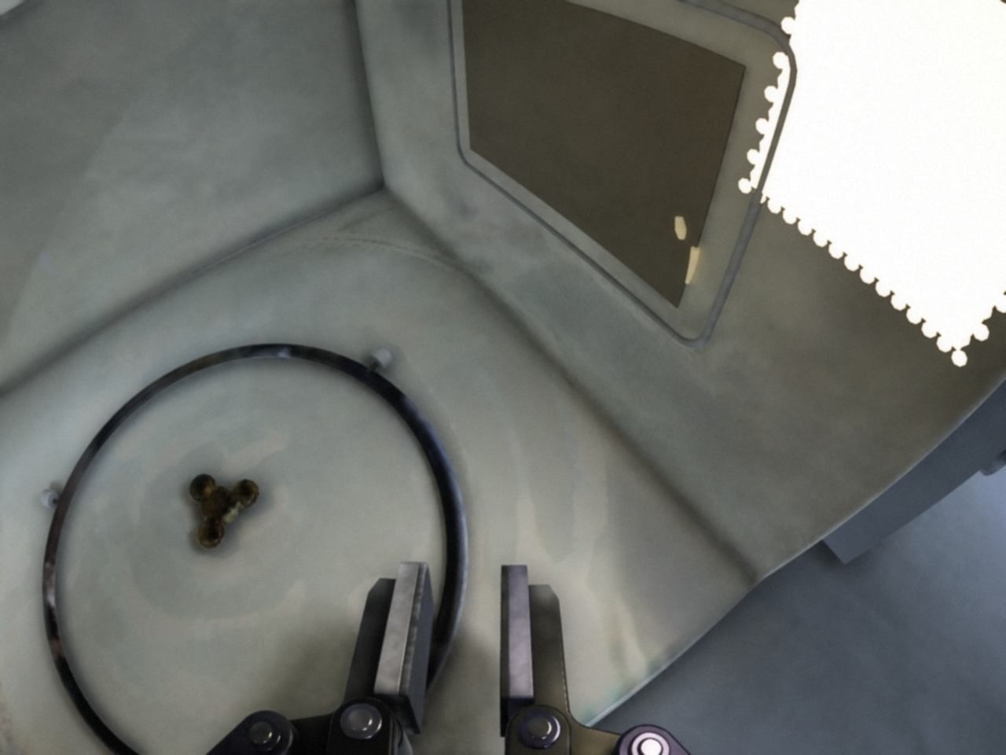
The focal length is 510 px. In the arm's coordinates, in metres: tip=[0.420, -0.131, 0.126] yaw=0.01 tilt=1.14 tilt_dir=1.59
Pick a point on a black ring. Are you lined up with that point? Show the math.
Black ring: pixel (455, 554)
Going straight down, the gripper lands at: (473, 610)
Offset right in the picture ≈ -0.005 m
Offset up in the picture ≈ 0.016 m
Picture right, in the arm's axes = (cos(yaw), sin(yaw)) = (cos(0.01), sin(0.01)) = (1.000, 0.010)
Picture up, in the arm's axes = (-sin(yaw), cos(yaw)) = (-0.010, 1.000)
Move = offset right * picture right + offset up * picture up = -0.005 * (1.000, 0.010) + 0.016 * (-0.010, 1.000) = (-0.005, 0.016) m
Goal = tip + move = (0.420, -0.131) + (-0.005, 0.016) = (0.415, -0.115) m
Distance to move = sqrt((-0.005)^2 + 0.016^2) = 0.017 m
Lined up (within 0.02 m)? 0.017 < 0.02, so yes
